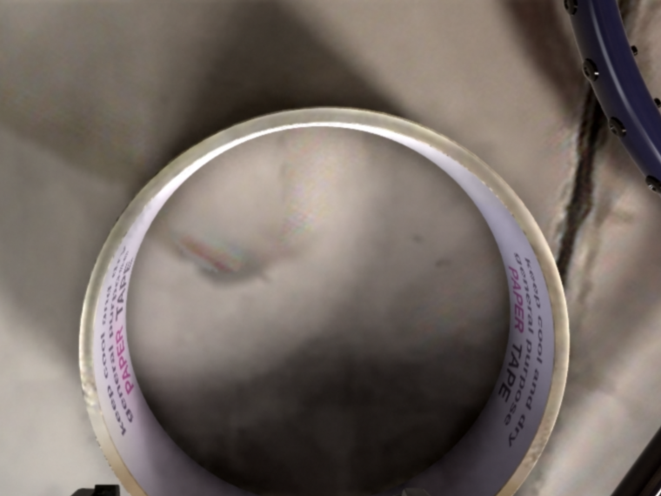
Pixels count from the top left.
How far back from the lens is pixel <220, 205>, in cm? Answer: 13.7 centimetres
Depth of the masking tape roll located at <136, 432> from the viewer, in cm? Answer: 12.9 centimetres
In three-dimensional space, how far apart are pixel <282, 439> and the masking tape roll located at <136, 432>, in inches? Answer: 1.2 inches
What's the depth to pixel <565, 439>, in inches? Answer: 5.9 inches
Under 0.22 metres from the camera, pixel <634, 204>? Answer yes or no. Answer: yes
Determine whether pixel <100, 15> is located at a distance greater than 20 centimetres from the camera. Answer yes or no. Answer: no
